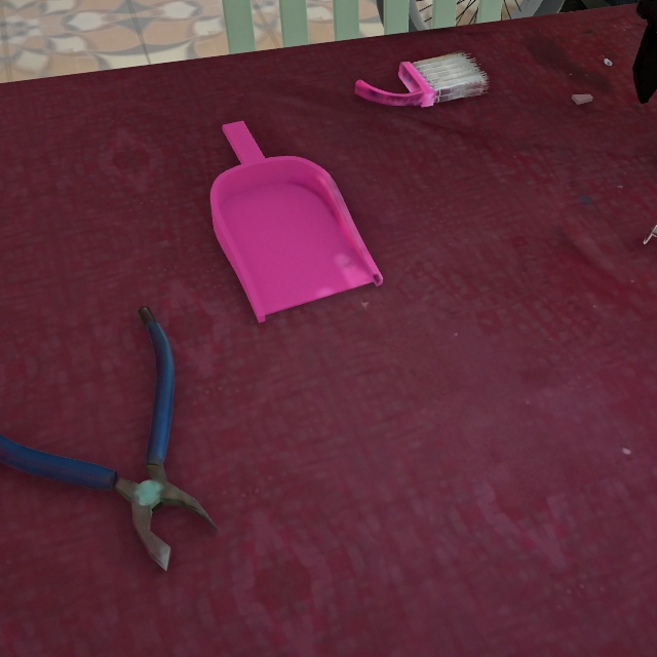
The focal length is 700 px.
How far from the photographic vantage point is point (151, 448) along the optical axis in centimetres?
34.9

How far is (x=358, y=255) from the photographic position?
1.463ft

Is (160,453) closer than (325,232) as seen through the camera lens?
Yes

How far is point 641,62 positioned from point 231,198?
11.62 inches

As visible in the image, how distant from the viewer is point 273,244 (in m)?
0.451

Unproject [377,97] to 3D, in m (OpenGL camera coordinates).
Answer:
(0.038, 0.180, -0.542)

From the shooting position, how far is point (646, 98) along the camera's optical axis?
19.85 inches

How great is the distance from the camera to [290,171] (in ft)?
1.577

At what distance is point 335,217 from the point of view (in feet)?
1.540

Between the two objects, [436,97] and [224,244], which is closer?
[224,244]

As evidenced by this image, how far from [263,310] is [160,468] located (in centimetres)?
11.7

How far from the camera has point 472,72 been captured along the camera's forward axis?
565mm

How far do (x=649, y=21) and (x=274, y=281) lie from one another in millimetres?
283

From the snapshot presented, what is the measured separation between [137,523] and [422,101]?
1.263 ft

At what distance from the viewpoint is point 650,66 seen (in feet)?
1.578

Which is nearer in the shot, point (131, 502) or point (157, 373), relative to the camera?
point (131, 502)

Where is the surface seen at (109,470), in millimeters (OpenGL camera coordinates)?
(-107, -70, -342)
